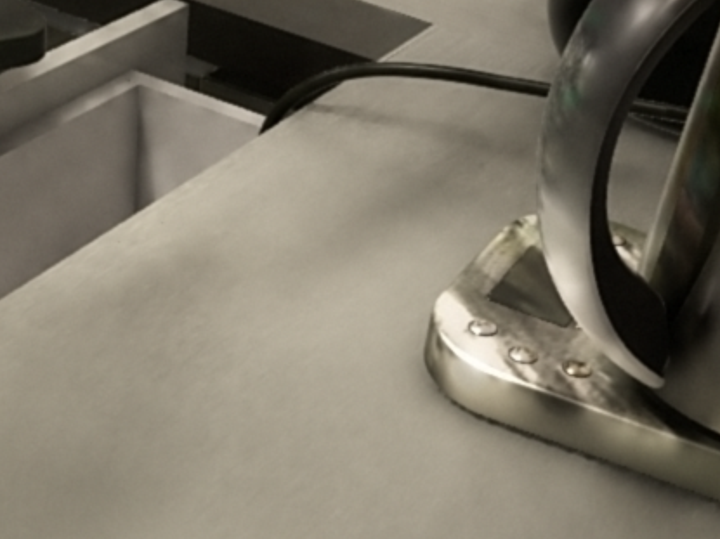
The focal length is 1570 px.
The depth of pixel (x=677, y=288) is 63.1 centimeters.
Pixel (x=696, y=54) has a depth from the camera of 89.8 centimeters.
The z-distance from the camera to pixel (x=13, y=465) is 61.1 centimeters.
